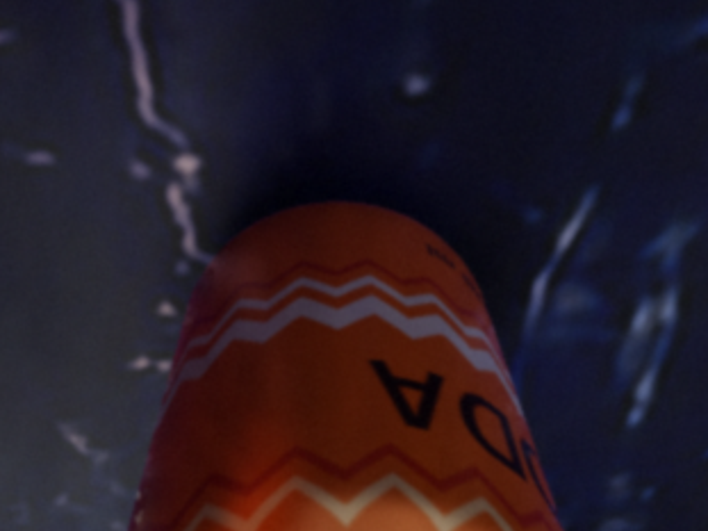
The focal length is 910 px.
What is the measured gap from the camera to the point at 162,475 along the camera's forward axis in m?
0.121

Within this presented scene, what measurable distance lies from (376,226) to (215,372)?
0.051m

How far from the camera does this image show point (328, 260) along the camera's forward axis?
0.516ft

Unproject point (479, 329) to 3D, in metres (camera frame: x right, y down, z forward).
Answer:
(0.022, 0.011, 0.157)

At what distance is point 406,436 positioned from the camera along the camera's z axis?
0.112 metres

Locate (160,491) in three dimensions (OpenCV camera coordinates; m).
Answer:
(-0.026, 0.030, 0.118)

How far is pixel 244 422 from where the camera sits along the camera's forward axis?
0.118 m

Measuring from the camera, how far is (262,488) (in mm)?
104

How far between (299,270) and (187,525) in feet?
0.197

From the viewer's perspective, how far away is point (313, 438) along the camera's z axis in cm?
11.1

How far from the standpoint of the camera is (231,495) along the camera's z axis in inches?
4.13

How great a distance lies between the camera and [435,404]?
122mm

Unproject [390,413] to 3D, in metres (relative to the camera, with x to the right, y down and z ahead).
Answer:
(0.005, 0.019, 0.116)

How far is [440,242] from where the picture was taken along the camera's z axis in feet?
0.601
